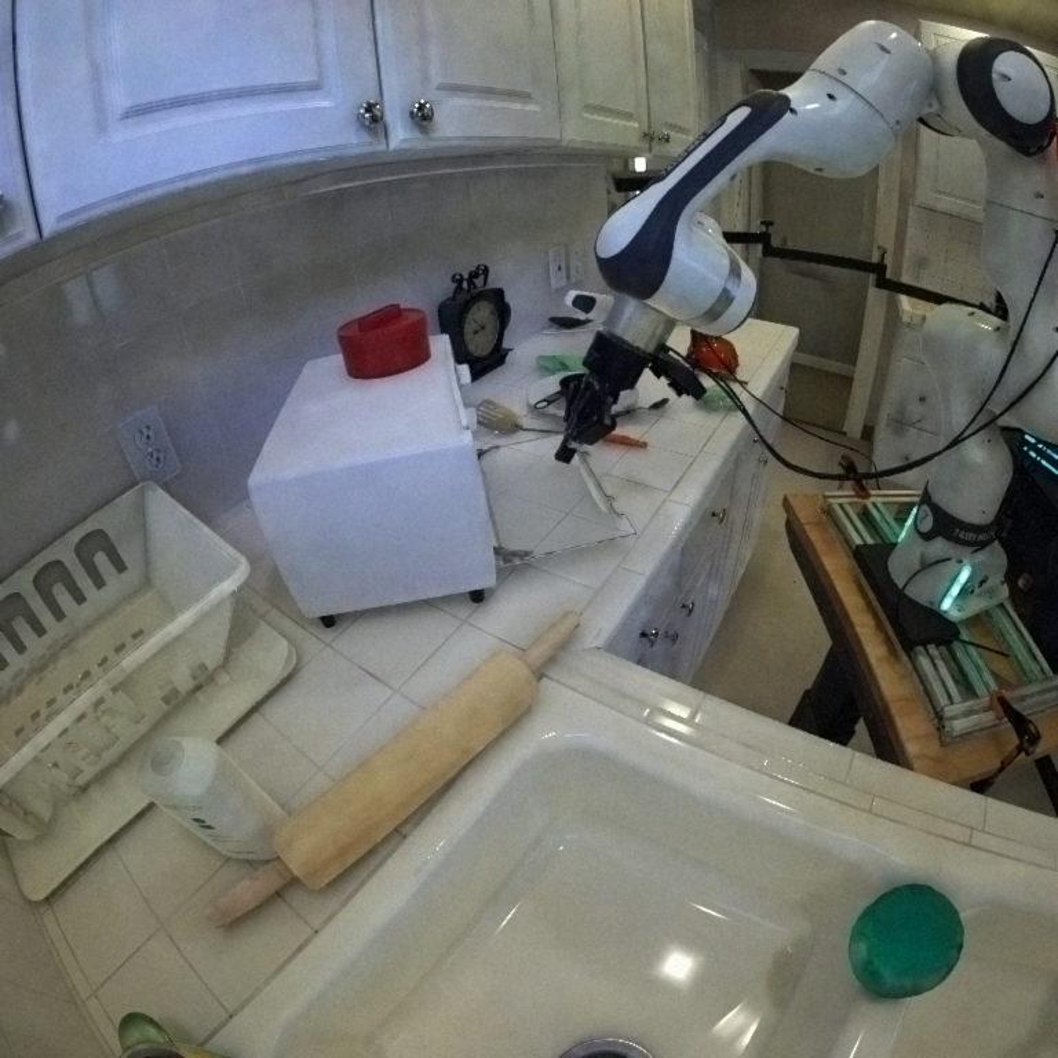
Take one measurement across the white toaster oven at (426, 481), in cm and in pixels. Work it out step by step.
True size ~ 29.0 cm
Endpoints: (381, 377), (480, 603)
Apparent size = sqrt((480 - 381)**2 + (603 - 377)**2) = 247 px
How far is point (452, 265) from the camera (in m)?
1.025
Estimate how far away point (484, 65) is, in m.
0.515
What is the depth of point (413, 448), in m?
0.466
